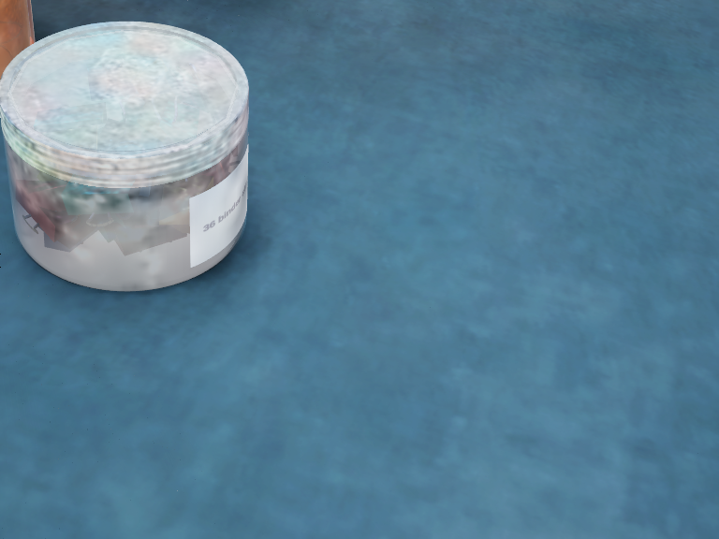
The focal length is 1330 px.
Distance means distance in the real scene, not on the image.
| the spot at (227, 240) to the spot at (207, 238) straight line | 1.5 cm |
| d(the spot at (225, 187), the spot at (202, 251)) | 2.9 cm |
| the spot at (227, 240) camera depth | 55.8 cm |
| the spot at (198, 231) to the spot at (222, 190) straight line | 1.9 cm |
| the spot at (225, 187) camera range | 53.8 cm |
